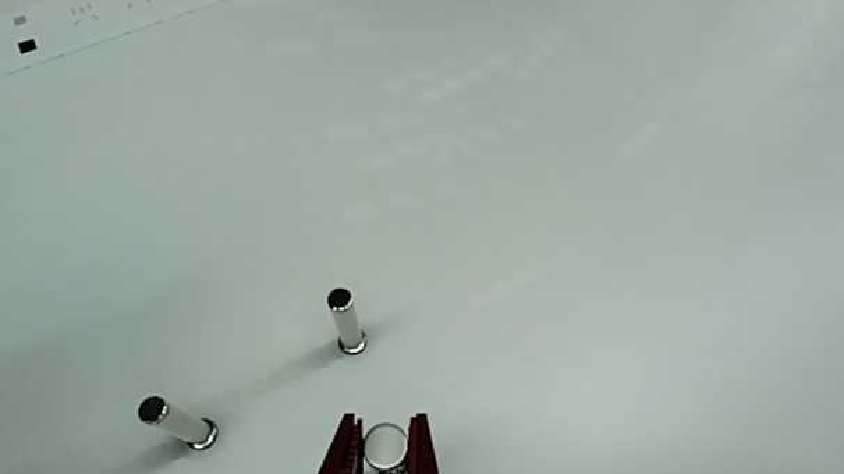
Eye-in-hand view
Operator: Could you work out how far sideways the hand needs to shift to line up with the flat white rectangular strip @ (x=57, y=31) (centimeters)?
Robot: Around 26.7 cm left.
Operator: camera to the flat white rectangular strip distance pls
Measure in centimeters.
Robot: About 40.2 cm.
